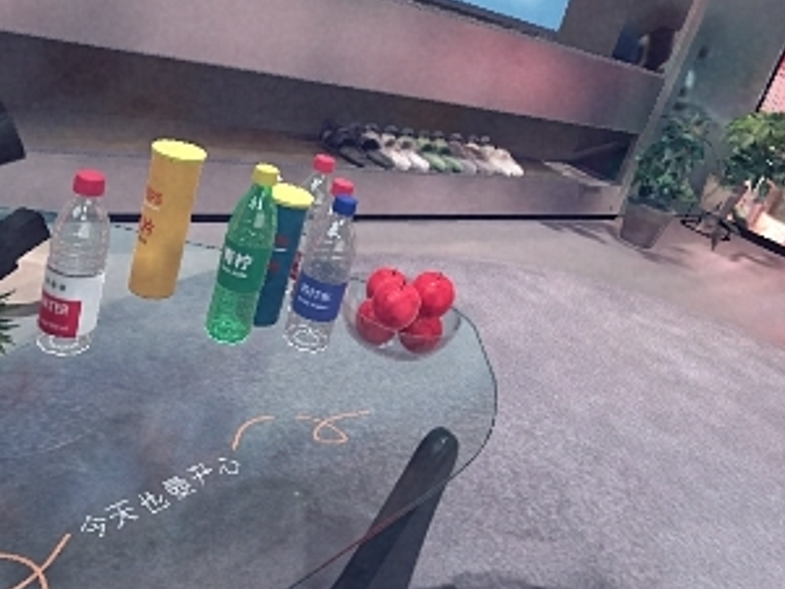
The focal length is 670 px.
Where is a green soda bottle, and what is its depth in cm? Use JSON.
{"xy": [234, 320], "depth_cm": 88.7}
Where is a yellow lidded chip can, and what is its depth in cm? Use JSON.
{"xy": [155, 252], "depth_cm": 92.7}
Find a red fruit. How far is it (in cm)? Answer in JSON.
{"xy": [393, 302], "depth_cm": 91.4}
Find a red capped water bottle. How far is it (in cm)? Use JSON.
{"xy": [82, 265], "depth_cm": 74.6}
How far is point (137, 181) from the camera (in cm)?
195.6
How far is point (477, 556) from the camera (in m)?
1.191
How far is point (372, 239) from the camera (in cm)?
245.3
